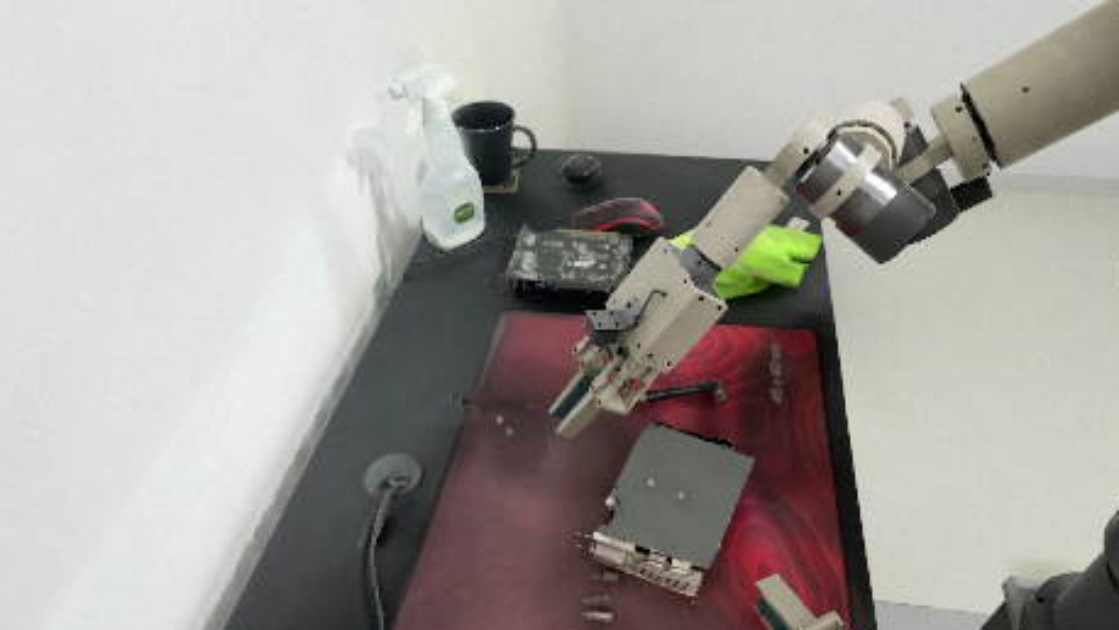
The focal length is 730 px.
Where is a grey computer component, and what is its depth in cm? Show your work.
Position in the image: (709, 477)
Endpoints: (616, 485), (725, 529)
Apparent size = sqrt((725 - 616)**2 + (529 - 485)**2) = 118 px
Real size ~ 11.0 cm
Distance from the camera = focal length * real size / apparent size = 730 * 11.0 / 118 = 68.1 cm
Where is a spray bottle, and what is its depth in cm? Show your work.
Position in the image: (441, 184)
Endpoints: (445, 122), (455, 248)
Apparent size = sqrt((455 - 445)**2 + (248 - 122)**2) = 126 px
Real size ~ 17.1 cm
Distance from the camera = focal length * real size / apparent size = 730 * 17.1 / 126 = 99.1 cm
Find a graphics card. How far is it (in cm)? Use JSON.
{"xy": [541, 257], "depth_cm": 95.3}
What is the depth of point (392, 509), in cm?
73.4
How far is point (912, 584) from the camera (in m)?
1.481
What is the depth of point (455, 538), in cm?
70.6
